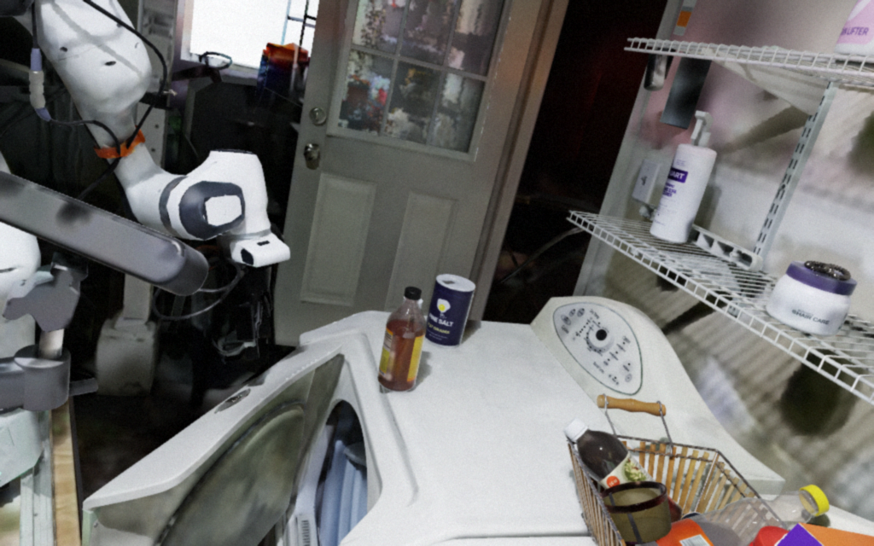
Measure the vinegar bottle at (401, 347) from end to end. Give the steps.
Physical span ≈ 17.1 cm
Endpoints: (392, 391), (412, 299)
Span in pixels = √((412 − 392)² + (391 − 299)²) = 94 px
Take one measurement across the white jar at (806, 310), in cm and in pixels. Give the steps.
Physical span ≈ 6.6 cm
Endpoints: (800, 330), (814, 287)
Span in pixels = √((814 − 800)² + (330 − 287)²) = 45 px
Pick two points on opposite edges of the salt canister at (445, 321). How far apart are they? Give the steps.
Physical span ≈ 15.8 cm
Endpoints: (439, 347), (457, 275)
Span in pixels = √((457 − 439)² + (347 − 275)²) = 74 px
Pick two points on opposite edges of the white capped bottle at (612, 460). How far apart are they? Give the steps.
Physical span ≈ 6.2 cm
Endpoints: (593, 478), (627, 449)
Span in pixels = √((627 − 593)² + (478 − 449)²) = 45 px
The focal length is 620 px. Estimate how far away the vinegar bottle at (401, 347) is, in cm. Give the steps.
Distance from the camera = focal length × physical span ÷ span in pixels = 620 × 17.1 ÷ 94 = 112.8 cm
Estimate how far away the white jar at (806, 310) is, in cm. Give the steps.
Distance from the camera = focal length × physical span ÷ span in pixels = 620 × 6.6 ÷ 45 = 90.9 cm
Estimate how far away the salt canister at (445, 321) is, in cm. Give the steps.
Distance from the camera = focal length × physical span ÷ span in pixels = 620 × 15.8 ÷ 74 = 132.4 cm
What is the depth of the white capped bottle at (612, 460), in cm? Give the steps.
Distance from the camera = focal length × physical span ÷ span in pixels = 620 × 6.2 ÷ 45 = 85.4 cm
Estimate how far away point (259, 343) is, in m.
2.672
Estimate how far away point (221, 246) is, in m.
1.001
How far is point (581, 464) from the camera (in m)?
0.825
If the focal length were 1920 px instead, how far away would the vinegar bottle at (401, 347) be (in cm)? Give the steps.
Distance from the camera = focal length × physical span ÷ span in pixels = 1920 × 17.1 ÷ 94 = 349.3 cm
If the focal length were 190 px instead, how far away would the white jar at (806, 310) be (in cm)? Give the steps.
Distance from the camera = focal length × physical span ÷ span in pixels = 190 × 6.6 ÷ 45 = 27.9 cm
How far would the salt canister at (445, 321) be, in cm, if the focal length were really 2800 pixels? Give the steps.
Distance from the camera = focal length × physical span ÷ span in pixels = 2800 × 15.8 ÷ 74 = 597.8 cm
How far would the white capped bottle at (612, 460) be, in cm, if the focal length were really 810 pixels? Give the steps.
Distance from the camera = focal length × physical span ÷ span in pixels = 810 × 6.2 ÷ 45 = 111.6 cm
